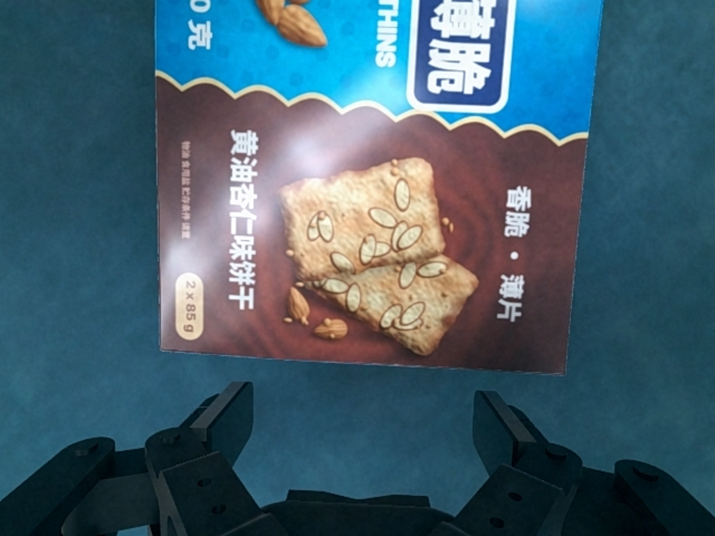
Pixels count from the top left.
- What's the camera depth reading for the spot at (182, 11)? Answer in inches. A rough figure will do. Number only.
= 4
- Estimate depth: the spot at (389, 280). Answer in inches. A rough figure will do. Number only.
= 5
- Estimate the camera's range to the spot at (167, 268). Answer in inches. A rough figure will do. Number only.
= 5
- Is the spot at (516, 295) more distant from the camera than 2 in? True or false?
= True.
